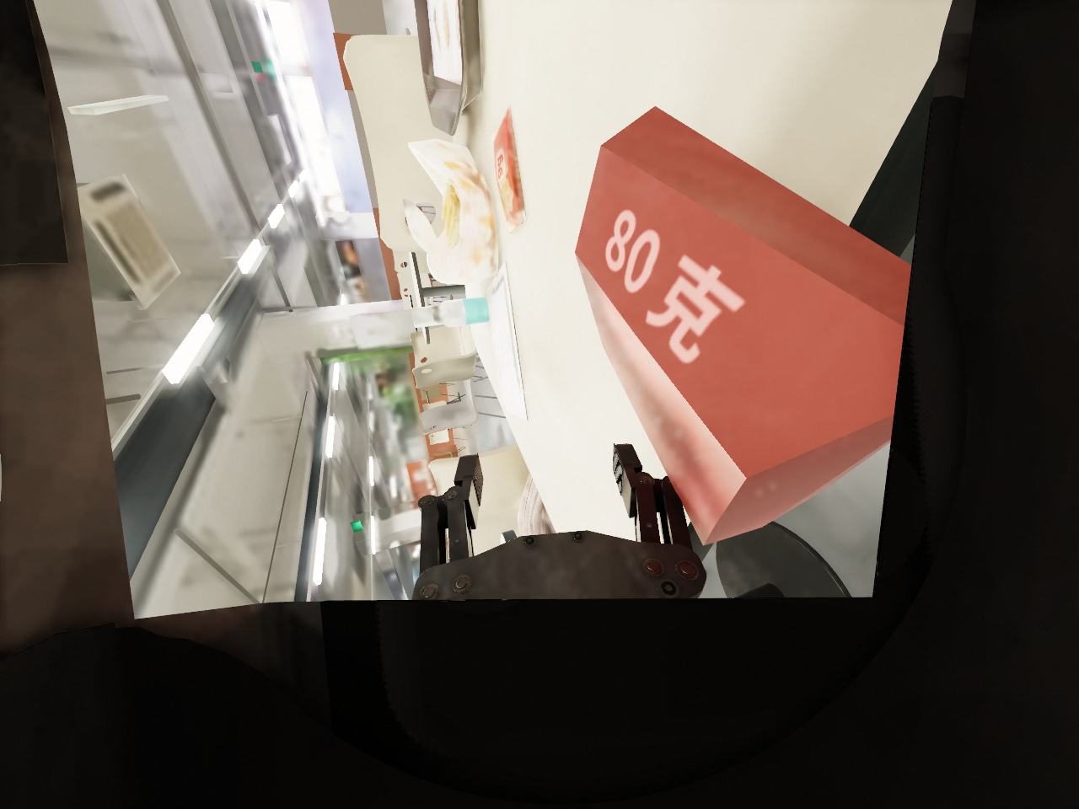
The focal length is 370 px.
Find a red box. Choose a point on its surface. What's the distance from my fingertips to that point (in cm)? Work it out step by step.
Where the fingertips would meet: pixel (546, 460), depth ≈ 18.1 cm
Red box: pixel (688, 276), depth ≈ 8.7 cm
Forward = object depth − fingertip depth = 8.7 − 18.1 = -9.4 cm
Right of the fingertips ≈ 3.1 cm
Down from the fingertips ≈ -5.7 cm
Distance = √(forward² + right² + down²) = √((-9.4)² + 3.1² + (-5.7)²) = 11.4 cm
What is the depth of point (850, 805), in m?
0.012
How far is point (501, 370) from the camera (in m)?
0.509
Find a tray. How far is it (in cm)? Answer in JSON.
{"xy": [447, 96], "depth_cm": 47.3}
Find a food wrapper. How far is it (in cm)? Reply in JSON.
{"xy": [464, 265], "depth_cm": 42.5}
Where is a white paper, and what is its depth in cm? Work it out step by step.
Position in the image: (502, 335)
Edges: (495, 274), (515, 415)
Apparent size = √((515 − 495)² + (415 − 274)²) = 142 px
Actual size ≈ 17.6 cm
Distance = focal length × actual size ÷ apparent size = 370 × 17.6 ÷ 142 = 45.9 cm
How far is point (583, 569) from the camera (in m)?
0.117
